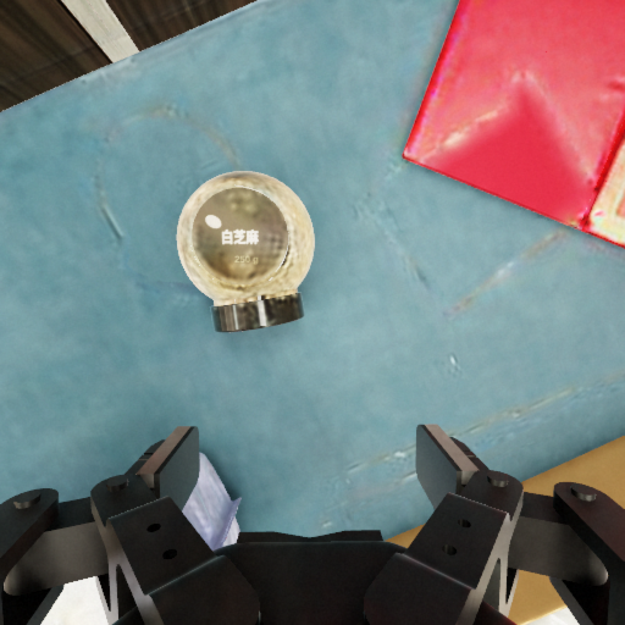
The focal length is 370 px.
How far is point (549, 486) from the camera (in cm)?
30.4
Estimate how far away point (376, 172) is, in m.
0.29
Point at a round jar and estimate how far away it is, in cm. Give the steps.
Pixel: (219, 248)
Edges: (177, 247), (312, 224)
Size in pixels = sqrt((312 - 177)**2 + (247 - 224)**2) = 137 px
Actual size ~ 8.7 cm
Distance from the camera = focal length * actual size / size in pixels = 370 * 8.7 / 137 = 23.5 cm
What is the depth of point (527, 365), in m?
0.31
